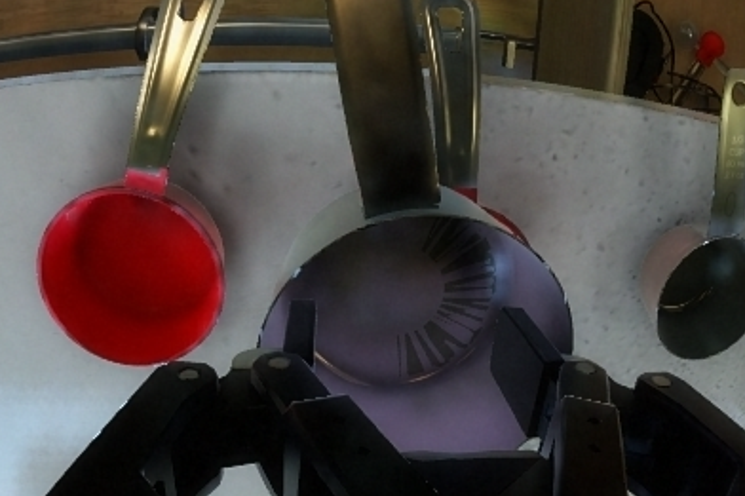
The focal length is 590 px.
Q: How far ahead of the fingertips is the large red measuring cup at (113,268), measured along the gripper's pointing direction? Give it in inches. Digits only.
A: 2.8
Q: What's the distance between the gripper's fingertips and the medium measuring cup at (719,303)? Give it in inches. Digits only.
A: 7.1
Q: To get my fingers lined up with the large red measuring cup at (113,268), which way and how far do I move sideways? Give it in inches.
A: left by 4.4
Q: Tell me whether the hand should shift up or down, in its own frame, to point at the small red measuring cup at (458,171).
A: up
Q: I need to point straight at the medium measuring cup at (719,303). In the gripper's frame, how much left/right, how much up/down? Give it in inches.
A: right by 6.6; down by 0.6
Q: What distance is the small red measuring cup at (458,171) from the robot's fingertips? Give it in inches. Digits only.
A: 2.3
